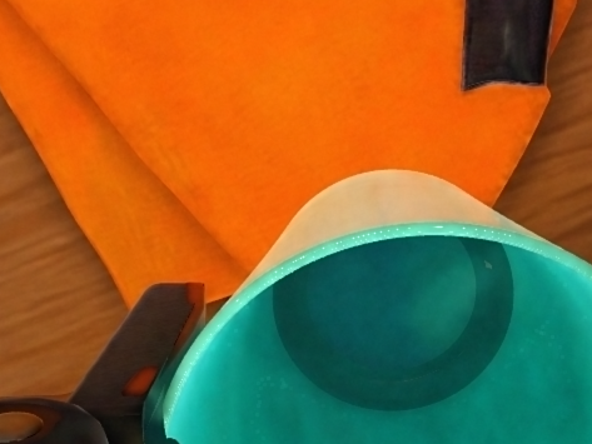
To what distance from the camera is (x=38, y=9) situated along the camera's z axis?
0.20 m

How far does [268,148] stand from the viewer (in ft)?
0.69

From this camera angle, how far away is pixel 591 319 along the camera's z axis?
9.4 centimetres

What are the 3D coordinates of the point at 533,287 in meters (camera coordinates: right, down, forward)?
(0.032, 0.009, 0.119)

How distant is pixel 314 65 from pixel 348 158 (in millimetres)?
22

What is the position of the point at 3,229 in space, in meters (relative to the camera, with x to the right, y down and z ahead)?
(-0.075, 0.002, 0.235)

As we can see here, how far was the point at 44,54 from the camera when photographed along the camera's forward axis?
0.22 m

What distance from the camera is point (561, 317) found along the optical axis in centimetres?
10.8

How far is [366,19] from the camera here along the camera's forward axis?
203mm

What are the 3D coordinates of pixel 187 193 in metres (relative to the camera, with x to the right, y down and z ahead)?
(-0.025, -0.006, 0.212)

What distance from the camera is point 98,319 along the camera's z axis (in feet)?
0.78

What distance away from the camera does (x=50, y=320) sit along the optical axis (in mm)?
240

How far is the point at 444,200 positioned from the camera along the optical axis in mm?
91
